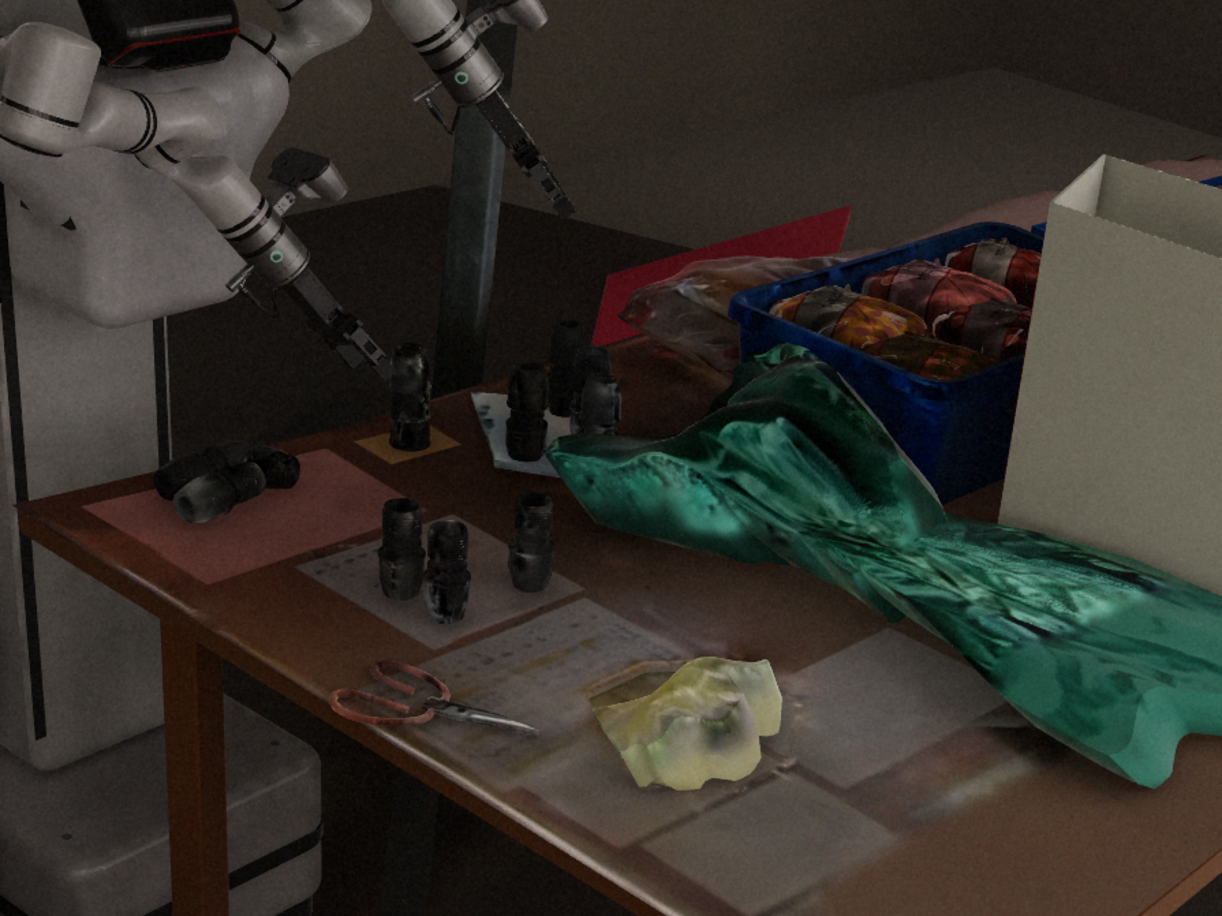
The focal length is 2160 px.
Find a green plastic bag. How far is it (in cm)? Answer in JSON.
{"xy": [802, 503], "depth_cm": 227.9}
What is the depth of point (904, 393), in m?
2.389
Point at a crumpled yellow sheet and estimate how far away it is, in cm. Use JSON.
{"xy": [706, 722], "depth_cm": 191.9}
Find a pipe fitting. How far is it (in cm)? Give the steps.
Position in the image: (234, 486)
Edges: (177, 513), (261, 470)
Size in pixels = √((261 − 177)² + (513 − 470)²) = 94 px
True size ≈ 10.1 cm
Depth = focal length × true size ÷ size in pixels = 2160 × 10.1 ÷ 94 = 232.1 cm
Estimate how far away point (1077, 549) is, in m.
2.299
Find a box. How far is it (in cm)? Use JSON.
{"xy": [1195, 361], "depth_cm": 217.7}
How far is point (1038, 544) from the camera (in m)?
2.296
